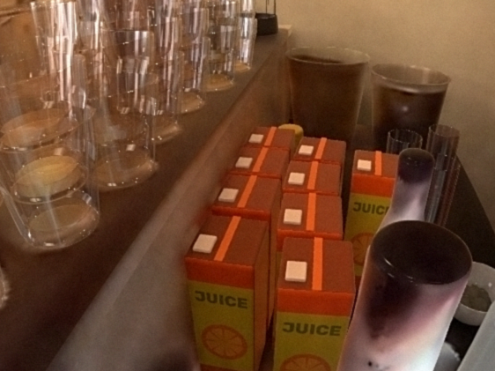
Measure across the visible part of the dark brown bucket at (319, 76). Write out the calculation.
Actual size ≈ 17.7 cm
Edges: (290, 87), (360, 102)
Size in the image = √((360 − 290)² + (102 − 87)²) = 72 px
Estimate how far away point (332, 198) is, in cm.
46.5
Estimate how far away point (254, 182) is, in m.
0.502
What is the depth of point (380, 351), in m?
0.260
